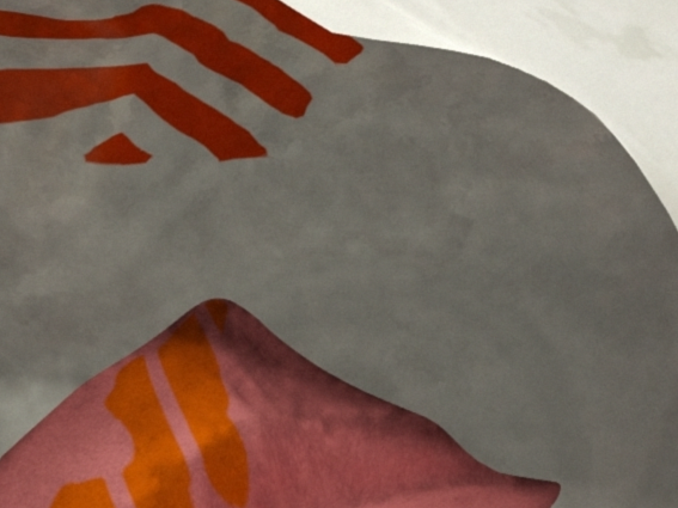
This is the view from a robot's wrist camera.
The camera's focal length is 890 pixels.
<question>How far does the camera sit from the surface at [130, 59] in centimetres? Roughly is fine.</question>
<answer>Somewhere near 29 cm.</answer>
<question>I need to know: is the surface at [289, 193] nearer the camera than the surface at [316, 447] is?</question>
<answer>Nope.</answer>
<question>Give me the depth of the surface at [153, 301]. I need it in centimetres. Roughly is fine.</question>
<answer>Its depth is about 38 cm.</answer>
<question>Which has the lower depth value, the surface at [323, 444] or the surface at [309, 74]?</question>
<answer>The surface at [323, 444] is closer to the camera.</answer>
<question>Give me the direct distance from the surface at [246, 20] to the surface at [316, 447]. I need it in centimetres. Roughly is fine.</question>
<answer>About 16 cm apart.</answer>
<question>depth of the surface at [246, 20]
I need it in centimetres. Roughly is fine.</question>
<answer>Its depth is about 33 cm.</answer>
